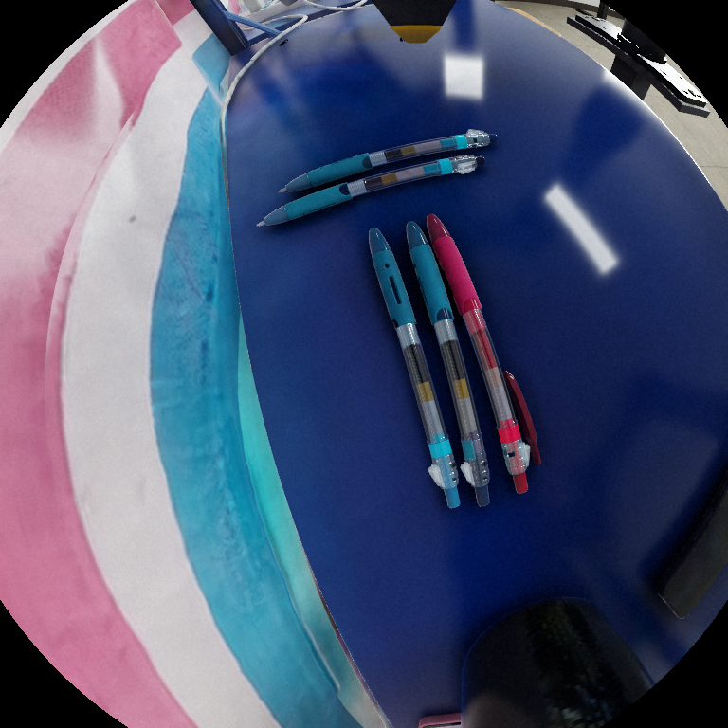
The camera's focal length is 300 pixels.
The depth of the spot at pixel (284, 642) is 155 mm.
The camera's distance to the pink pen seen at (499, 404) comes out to 120 mm.
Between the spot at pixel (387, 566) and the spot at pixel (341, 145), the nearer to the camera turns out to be the spot at pixel (387, 566).
